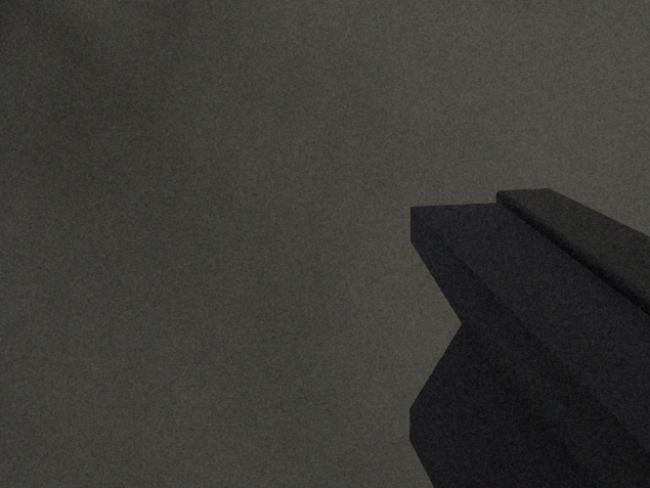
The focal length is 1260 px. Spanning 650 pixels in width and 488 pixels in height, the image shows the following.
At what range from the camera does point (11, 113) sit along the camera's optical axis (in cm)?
25.3

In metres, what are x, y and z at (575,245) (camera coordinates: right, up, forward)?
(0.017, 0.000, 0.090)

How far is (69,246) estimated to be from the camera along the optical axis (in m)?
0.252

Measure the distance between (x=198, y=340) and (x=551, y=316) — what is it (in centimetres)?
18.2

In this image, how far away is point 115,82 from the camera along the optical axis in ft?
0.845

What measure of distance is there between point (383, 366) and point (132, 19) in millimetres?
88

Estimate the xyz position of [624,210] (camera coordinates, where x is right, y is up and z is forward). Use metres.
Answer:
(0.062, 0.007, 0.272)

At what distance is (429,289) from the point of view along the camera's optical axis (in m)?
0.263

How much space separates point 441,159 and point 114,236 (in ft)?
0.230

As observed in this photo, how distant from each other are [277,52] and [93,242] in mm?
55

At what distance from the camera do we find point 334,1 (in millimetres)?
267

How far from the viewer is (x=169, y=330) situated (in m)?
0.253

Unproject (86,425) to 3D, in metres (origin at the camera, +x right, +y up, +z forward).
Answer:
(-0.048, -0.036, 0.248)

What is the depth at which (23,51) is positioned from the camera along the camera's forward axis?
0.255 metres

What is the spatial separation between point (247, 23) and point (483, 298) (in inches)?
7.40

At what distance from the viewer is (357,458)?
0.256m

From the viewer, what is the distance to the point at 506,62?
0.271m

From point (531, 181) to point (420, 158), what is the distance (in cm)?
2.4
